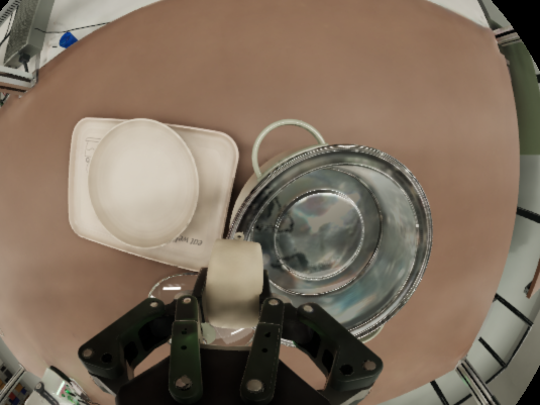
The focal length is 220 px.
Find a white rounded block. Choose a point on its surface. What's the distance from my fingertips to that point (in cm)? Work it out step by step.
Where the fingertips would meet: at (236, 281), depth ≈ 16.4 cm
White rounded block: at (226, 289), depth ≈ 12.6 cm
Forward = object depth - fingertip depth = 12.6 - 16.4 = -3.8 cm
Right of the fingertips ≈ -0.3 cm
Down from the fingertips ≈ -0.6 cm
Distance = √(forward² + right² + down²) = √((-3.8)² + (-0.3)² + (-0.6)²) = 3.9 cm
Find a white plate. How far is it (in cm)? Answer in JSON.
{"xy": [130, 201], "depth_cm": 32.8}
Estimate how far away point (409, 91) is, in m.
0.272
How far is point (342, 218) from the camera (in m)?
0.284
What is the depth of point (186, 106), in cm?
29.5
